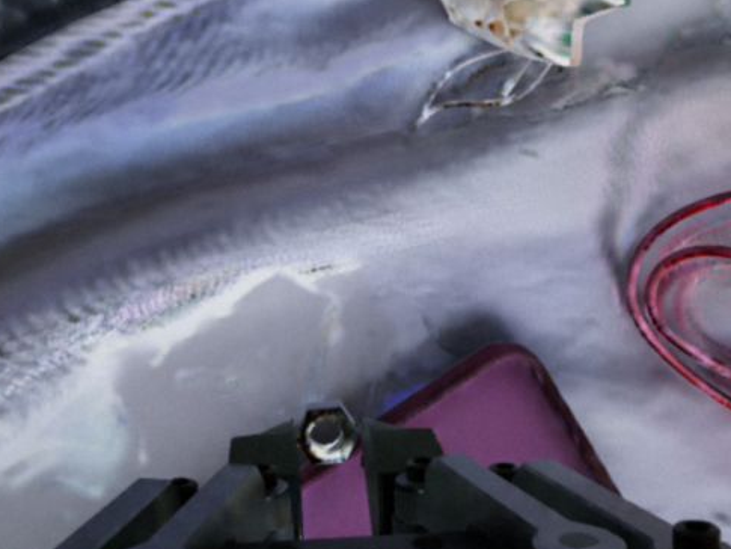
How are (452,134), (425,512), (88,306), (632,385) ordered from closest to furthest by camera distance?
(425,512) < (88,306) < (452,134) < (632,385)

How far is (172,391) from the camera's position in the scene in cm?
27.4

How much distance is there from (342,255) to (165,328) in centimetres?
5.1

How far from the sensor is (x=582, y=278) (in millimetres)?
295

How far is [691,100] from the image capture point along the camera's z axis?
282 mm

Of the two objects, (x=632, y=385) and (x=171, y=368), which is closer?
(x=171, y=368)

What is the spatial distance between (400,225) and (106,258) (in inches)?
3.01

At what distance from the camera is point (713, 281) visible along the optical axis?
0.996 ft

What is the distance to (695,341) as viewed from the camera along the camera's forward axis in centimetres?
30.5

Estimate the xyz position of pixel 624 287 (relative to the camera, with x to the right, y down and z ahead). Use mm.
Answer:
(73, 4, 294)

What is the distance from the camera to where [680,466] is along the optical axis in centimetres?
31.1

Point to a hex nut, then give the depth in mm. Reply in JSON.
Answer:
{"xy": [324, 456], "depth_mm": 228}

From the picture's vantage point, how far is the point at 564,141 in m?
0.274

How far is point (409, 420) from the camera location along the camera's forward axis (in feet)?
0.906

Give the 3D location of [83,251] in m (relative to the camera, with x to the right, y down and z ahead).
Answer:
(-0.070, -0.006, 0.253)

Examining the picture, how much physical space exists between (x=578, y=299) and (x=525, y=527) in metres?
0.172

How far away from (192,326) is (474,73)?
0.101 m

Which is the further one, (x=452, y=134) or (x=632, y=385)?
(x=632, y=385)

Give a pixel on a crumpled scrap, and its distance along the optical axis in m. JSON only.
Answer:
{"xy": [549, 27], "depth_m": 0.258}
